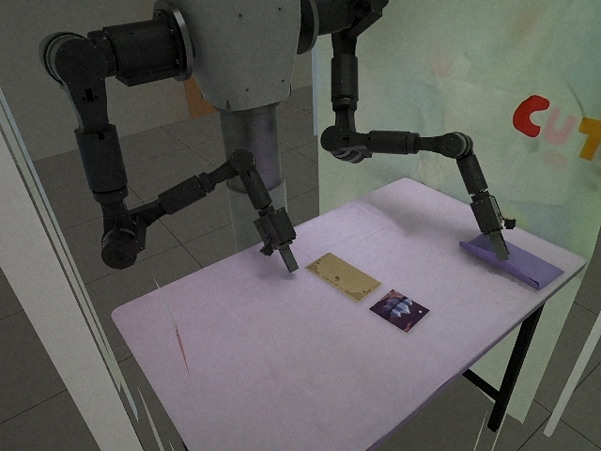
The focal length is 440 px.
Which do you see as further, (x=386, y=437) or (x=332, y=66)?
(x=332, y=66)

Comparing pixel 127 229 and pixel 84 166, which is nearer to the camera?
pixel 84 166

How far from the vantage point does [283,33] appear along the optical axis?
106.4cm

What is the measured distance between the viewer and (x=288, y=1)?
1.040m

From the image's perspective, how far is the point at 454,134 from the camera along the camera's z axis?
1.019m

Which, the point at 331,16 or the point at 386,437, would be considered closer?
the point at 386,437

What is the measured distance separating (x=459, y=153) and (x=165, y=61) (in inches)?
27.55

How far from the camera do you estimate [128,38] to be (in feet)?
3.038

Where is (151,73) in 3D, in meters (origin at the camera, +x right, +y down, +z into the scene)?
(-0.330, -0.337, 0.987)

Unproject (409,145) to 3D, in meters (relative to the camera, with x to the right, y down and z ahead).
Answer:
(0.272, -0.200, 1.108)

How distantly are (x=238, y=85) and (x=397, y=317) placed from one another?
650 mm

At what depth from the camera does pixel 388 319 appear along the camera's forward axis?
971 millimetres

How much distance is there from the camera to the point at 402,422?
0.783 meters

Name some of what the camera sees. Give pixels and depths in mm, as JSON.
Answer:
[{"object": "flat purple rectangle", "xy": [517, 267], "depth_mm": 1083}, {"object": "tan rectangular paper", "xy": [361, 281], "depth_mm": 1076}]

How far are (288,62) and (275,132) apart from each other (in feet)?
0.630

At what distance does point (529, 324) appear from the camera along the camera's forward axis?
1.231 meters

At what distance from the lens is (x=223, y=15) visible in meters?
0.963

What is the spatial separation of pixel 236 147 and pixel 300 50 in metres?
0.319
